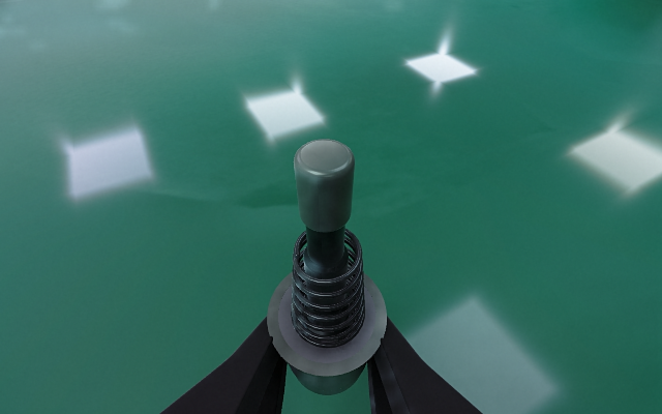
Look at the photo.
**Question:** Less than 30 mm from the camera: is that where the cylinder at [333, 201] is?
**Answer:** nope

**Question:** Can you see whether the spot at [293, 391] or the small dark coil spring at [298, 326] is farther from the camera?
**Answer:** the spot at [293, 391]

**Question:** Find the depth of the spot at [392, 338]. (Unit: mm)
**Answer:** about 79 mm

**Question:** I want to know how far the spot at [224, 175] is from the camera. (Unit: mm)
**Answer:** about 257 mm

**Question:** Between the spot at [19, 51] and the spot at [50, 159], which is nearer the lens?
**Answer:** the spot at [50, 159]

